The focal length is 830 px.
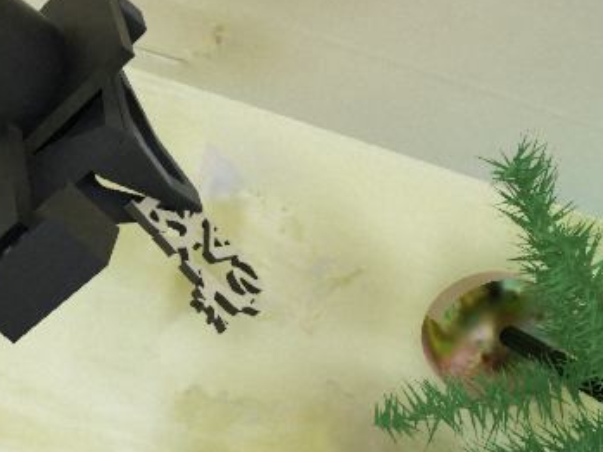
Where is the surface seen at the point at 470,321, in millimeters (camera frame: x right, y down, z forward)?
(86, 49, 425)

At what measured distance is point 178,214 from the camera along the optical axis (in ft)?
1.19

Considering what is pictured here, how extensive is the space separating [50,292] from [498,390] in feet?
0.62

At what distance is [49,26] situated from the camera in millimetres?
293

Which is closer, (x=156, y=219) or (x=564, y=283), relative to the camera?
(x=564, y=283)

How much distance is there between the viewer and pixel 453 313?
42.2cm

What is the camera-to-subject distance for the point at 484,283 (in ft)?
1.40

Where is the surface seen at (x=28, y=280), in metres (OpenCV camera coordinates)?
(-0.080, 0.016, 0.238)

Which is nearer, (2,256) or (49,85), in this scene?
(2,256)

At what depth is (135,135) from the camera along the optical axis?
0.30m

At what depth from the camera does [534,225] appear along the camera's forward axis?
0.31 metres

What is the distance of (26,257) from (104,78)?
0.243ft

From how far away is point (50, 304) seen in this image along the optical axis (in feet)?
0.79

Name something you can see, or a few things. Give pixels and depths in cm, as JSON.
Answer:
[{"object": "small green artificial tree", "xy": [484, 332], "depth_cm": 42.8}]

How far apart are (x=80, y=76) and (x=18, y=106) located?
24 millimetres

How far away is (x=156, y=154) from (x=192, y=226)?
0.118 feet

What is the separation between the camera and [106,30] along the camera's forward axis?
282 mm
